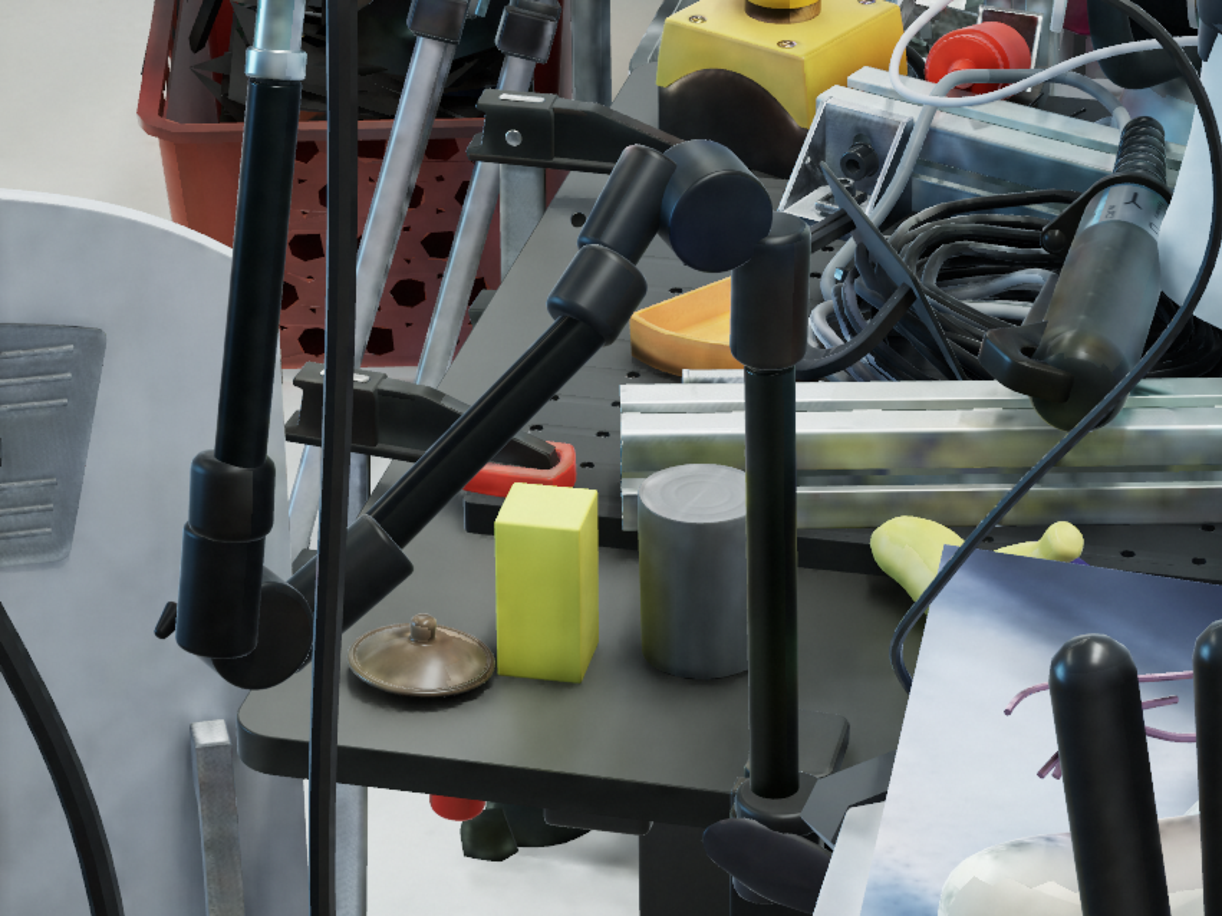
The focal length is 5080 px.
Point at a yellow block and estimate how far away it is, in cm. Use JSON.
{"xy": [556, 625], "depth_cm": 173.5}
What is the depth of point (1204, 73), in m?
1.845
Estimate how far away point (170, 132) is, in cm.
340.7
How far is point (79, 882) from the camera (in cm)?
185.0
